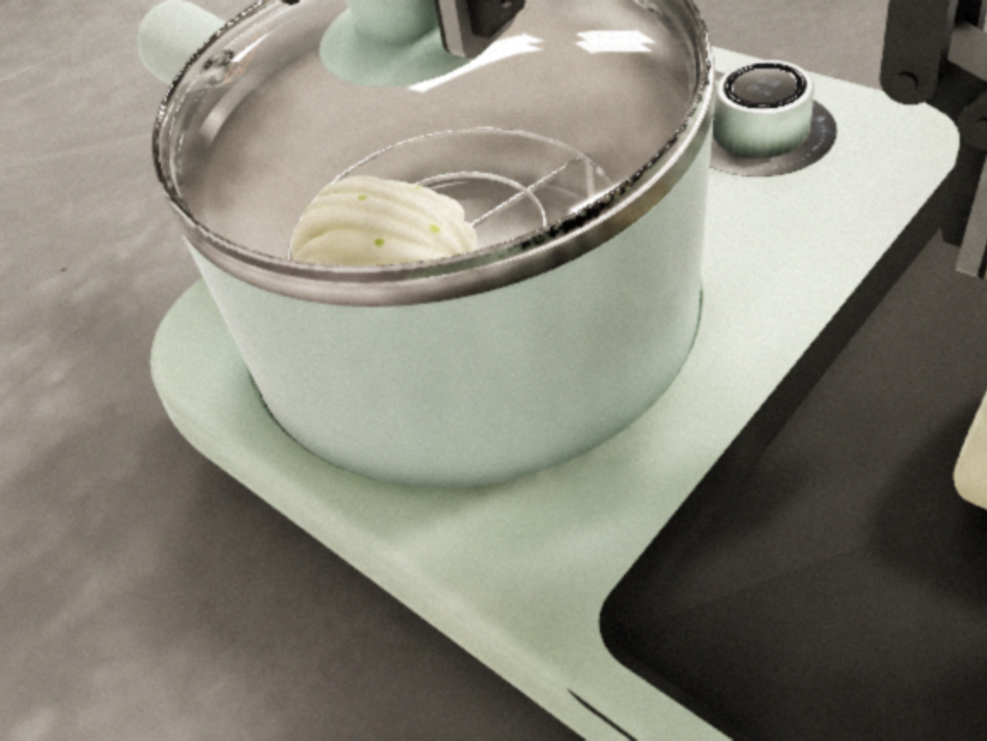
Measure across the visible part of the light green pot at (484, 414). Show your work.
Actual size: about 13.3 cm
Edges: (248, 368), (704, 237)
Size in the image = sqrt((704 - 248)^2 + (368 - 237)^2) = 474 px
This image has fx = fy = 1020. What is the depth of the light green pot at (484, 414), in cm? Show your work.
Depth = focal length * actual size / size in the image = 1020 * 13.3 / 474 = 28.6 cm
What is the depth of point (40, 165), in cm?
57.0
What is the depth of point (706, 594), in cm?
27.6
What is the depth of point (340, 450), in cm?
30.9
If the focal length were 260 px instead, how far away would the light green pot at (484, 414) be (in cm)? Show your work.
Depth = focal length * actual size / size in the image = 260 * 13.3 / 474 = 7.3 cm
